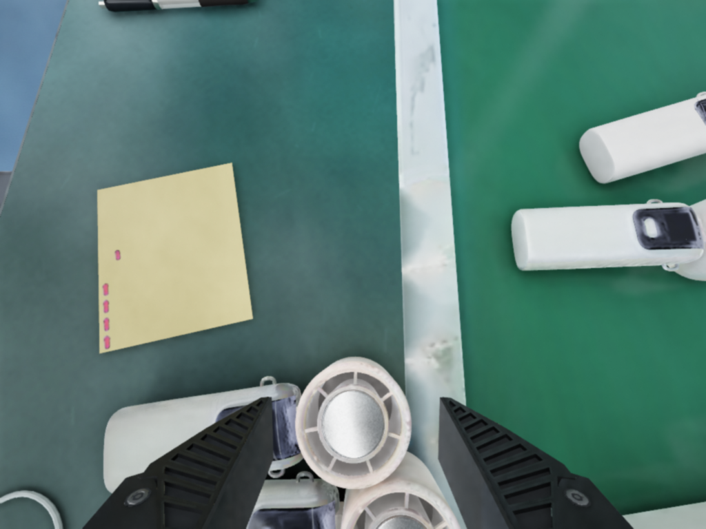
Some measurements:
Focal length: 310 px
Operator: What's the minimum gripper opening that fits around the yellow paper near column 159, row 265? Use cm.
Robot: Something like 10.2 cm.
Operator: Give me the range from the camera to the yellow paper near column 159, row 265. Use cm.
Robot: I'd say 21.8 cm.
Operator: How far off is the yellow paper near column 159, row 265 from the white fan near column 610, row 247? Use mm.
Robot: Just about 304 mm.
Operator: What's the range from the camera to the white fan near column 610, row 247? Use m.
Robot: The white fan near column 610, row 247 sits about 0.199 m away.
